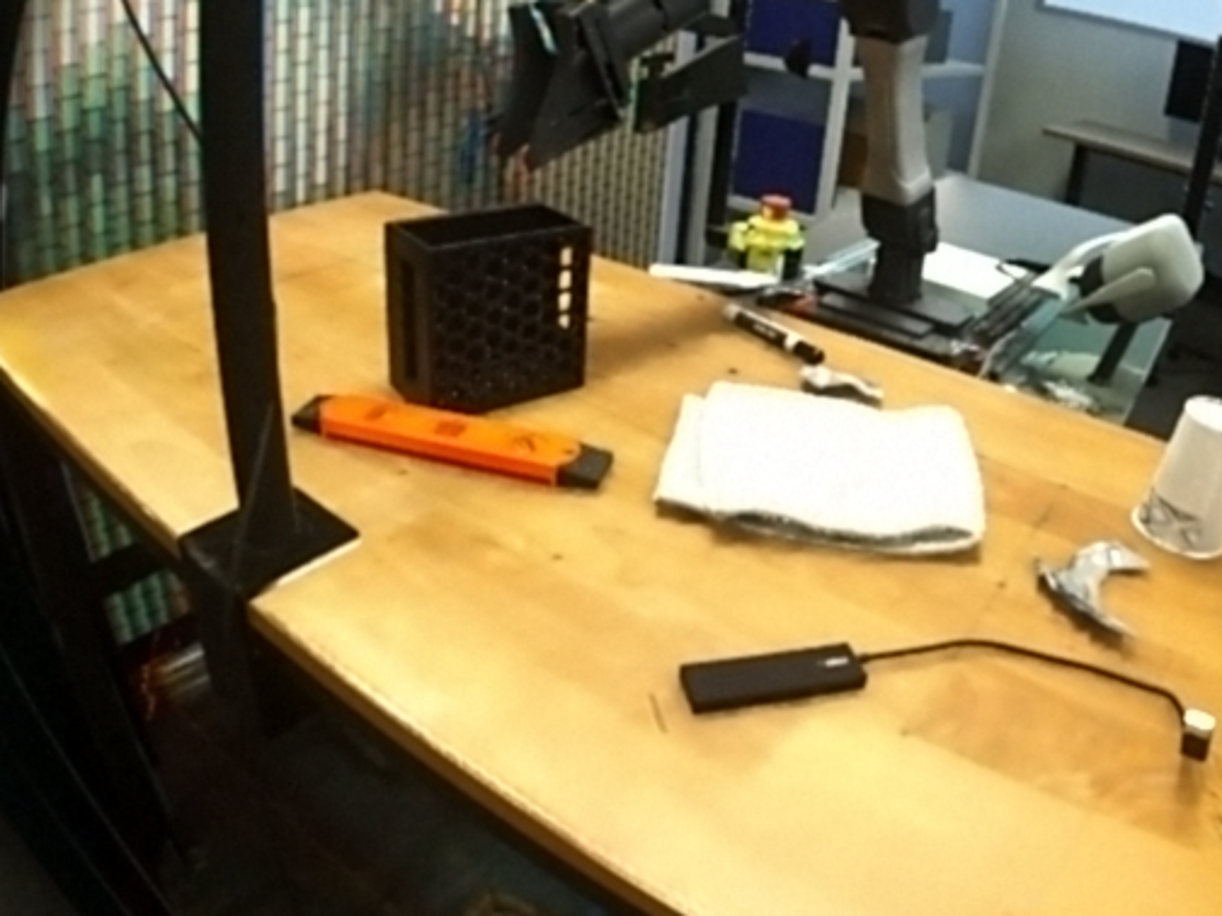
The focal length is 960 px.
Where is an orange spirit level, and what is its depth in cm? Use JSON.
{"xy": [493, 447], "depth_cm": 61.9}
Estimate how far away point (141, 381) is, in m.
0.677
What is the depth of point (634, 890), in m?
0.356
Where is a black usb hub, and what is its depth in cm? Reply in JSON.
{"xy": [760, 687], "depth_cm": 45.3}
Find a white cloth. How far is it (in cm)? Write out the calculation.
Position in the image: (803, 495)
Opposite edges: (666, 453), (981, 488)
Apparent size = √((981 − 666)² + (488 − 453)²) = 317 px
Physical size ≈ 21.6 cm
Distance from the camera = focal length × physical size ÷ apparent size = 960 × 21.6 ÷ 317 = 65.4 cm
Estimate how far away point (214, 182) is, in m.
0.415
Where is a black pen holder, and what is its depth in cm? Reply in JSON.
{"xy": [466, 272], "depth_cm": 63.8}
